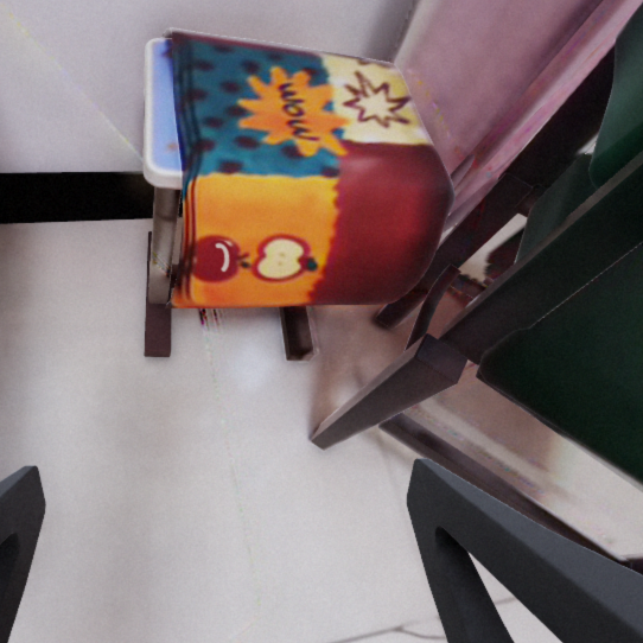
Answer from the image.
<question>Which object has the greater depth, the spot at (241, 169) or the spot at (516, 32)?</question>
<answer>the spot at (516, 32)</answer>
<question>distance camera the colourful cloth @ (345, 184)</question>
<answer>516 mm</answer>
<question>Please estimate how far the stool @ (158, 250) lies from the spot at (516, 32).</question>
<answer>539 mm</answer>
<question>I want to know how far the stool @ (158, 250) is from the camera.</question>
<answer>680 mm</answer>
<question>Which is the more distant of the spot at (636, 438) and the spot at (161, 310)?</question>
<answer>the spot at (161, 310)</answer>
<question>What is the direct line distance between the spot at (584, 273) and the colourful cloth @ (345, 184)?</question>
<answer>232 mm</answer>
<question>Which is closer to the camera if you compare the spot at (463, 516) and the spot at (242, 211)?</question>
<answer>the spot at (463, 516)</answer>
